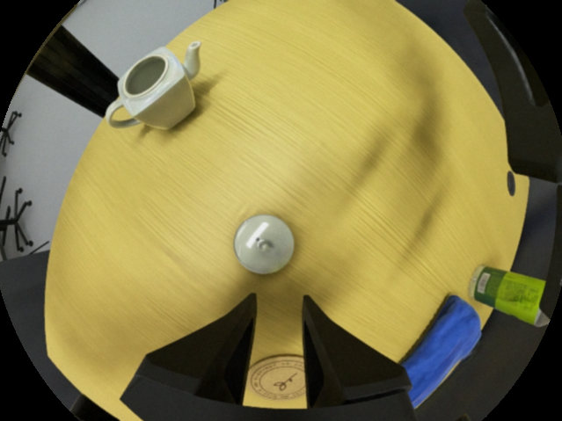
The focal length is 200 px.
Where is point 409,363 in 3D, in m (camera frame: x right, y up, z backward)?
(0.187, -0.222, -0.188)

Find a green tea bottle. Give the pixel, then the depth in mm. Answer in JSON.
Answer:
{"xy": [486, 279], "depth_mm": 184}

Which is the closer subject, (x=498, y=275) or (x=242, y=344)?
(x=242, y=344)

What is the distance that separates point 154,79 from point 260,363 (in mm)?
340

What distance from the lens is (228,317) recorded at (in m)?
0.07

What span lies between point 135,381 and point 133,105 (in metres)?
0.18

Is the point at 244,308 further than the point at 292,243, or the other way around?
the point at 292,243

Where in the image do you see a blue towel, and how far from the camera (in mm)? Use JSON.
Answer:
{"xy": [450, 337], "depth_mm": 172}

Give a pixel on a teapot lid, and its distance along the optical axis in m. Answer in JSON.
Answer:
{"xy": [257, 247], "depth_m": 0.180}

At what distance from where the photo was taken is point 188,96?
152 millimetres

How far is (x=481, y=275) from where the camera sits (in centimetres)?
19.7

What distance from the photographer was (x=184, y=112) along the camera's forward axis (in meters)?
0.17

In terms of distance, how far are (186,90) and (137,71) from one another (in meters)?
0.07

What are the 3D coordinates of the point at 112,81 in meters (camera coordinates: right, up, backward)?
(-0.373, 0.286, -0.264)

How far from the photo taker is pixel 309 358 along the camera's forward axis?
7.9 centimetres

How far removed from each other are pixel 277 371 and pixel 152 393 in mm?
226

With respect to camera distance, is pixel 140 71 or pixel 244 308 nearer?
pixel 244 308

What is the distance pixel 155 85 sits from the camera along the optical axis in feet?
0.38

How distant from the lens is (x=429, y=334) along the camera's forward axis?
0.635 ft

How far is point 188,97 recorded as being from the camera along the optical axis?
154 millimetres
